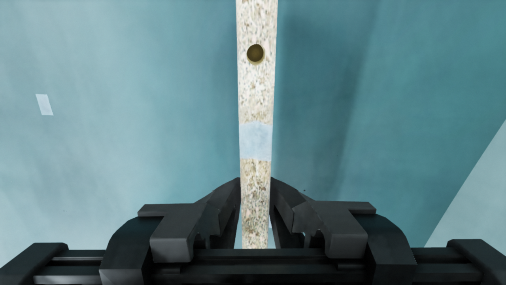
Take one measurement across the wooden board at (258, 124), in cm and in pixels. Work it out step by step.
Real span ≈ 1.6 cm
Opposite edges: (238, 124), (272, 124)
Span in pixels = 272 − 238 = 34 px
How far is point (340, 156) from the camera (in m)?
0.202
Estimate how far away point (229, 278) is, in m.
0.064
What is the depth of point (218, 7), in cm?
15.6
